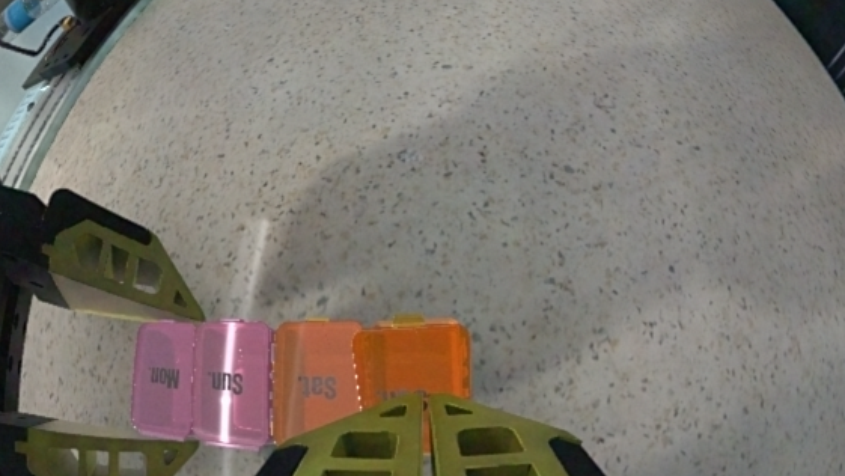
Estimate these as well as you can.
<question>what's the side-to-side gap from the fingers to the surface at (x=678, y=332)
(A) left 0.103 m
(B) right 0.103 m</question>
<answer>(B) right 0.103 m</answer>
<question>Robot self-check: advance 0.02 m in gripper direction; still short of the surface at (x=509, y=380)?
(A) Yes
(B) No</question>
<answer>(A) Yes</answer>
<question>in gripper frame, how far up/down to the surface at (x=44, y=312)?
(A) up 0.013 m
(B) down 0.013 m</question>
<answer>(B) down 0.013 m</answer>
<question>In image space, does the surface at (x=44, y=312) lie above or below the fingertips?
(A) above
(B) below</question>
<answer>(A) above</answer>
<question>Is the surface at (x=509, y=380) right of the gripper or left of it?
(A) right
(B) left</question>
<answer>(A) right</answer>
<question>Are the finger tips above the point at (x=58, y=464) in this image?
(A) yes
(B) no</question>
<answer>(A) yes</answer>
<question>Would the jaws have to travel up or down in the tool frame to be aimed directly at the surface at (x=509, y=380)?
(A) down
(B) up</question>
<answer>(A) down</answer>
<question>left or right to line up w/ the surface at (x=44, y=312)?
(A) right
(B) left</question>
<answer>(B) left</answer>
